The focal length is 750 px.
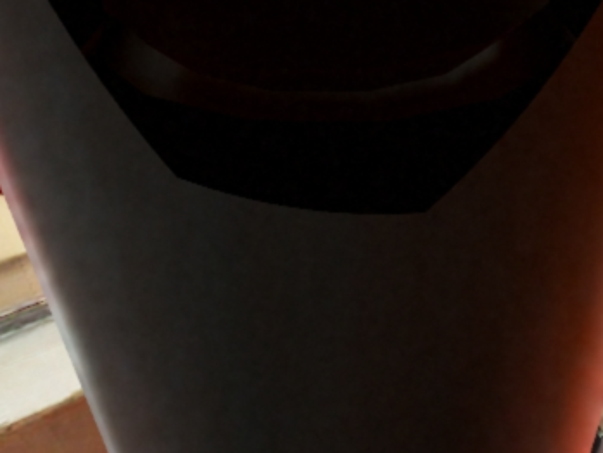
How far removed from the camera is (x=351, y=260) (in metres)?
0.019

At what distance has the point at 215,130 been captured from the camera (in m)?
0.022

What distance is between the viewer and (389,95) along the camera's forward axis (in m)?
0.023

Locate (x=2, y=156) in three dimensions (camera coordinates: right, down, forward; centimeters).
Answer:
(-0.9, -0.2, 2.3)

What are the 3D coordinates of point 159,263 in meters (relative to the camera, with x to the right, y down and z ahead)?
(-0.004, 0.001, 0.020)

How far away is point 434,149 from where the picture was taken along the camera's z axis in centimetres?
2.1

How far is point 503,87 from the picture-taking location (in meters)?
0.023

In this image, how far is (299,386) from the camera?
0.022 meters

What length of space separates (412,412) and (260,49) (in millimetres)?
12

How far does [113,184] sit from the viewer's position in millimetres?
19

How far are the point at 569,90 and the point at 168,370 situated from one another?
14 millimetres

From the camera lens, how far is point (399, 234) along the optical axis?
1.8cm

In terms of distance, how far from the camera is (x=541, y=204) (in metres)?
0.019

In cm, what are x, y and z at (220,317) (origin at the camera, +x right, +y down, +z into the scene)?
(-0.2, 0.2, 2.1)
